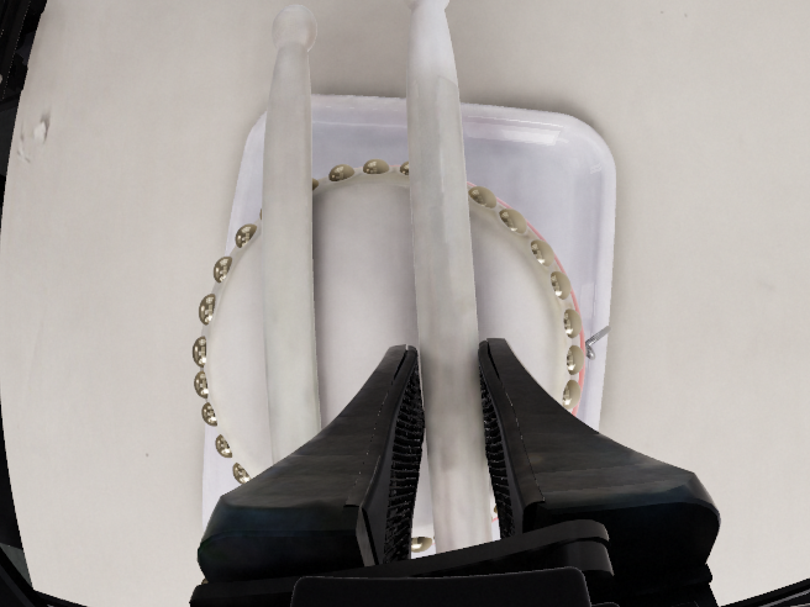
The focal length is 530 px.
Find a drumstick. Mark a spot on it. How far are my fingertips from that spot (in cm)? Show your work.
Where the fingertips would meet: at (450, 380), depth ≈ 12.8 cm
Drumstick: at (431, 88), depth ≈ 12.8 cm
Ahead = object depth - fingertip depth = 12.8 - 12.8 = 0.0 cm
Right of the fingertips ≈ -0.5 cm
Down from the fingertips ≈ -7.3 cm
Straight-line distance = √(ahead² + right² + down²) = √(0.0² + (-0.5)² + (-7.3)²) = 7.3 cm
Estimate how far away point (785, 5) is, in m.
0.29
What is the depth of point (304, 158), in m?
0.14
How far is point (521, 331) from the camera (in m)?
0.15
